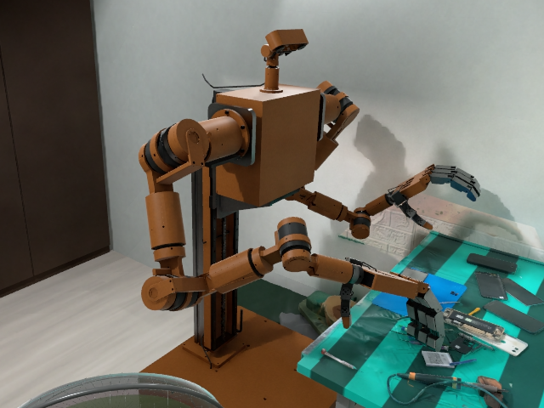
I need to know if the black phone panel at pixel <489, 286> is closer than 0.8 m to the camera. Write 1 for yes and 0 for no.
0
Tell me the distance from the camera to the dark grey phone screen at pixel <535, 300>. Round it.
1.5 m
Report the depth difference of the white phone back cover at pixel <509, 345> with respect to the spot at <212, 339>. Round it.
-0.5 m
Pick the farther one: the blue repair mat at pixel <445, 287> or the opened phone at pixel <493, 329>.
The blue repair mat
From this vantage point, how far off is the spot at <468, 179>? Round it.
1.7 m
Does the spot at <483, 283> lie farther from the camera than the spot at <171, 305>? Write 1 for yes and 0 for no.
1
